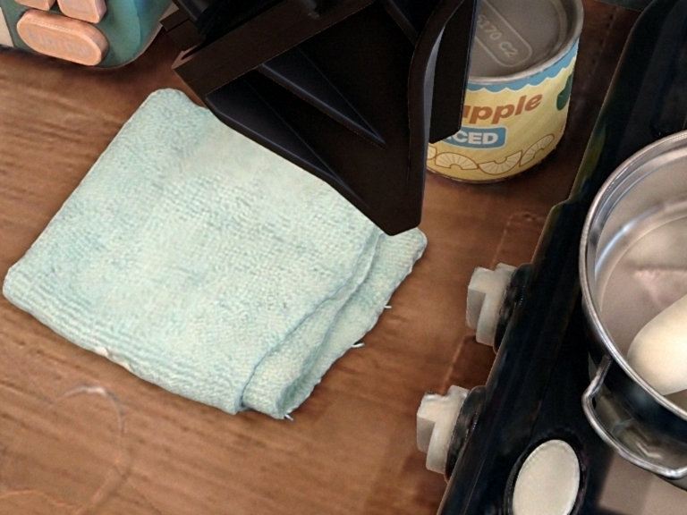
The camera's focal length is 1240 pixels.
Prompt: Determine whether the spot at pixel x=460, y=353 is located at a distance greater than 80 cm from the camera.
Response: no

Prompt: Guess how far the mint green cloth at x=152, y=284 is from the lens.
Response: 43.0 cm

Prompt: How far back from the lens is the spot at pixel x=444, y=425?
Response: 36.6 cm

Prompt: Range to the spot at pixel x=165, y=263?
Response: 43.5 cm

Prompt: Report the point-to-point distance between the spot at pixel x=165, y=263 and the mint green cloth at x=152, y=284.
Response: 0.9 cm

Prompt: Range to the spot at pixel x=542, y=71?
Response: 41.7 cm

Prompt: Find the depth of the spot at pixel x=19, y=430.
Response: 41.2 cm

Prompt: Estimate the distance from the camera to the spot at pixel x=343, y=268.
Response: 43.2 cm

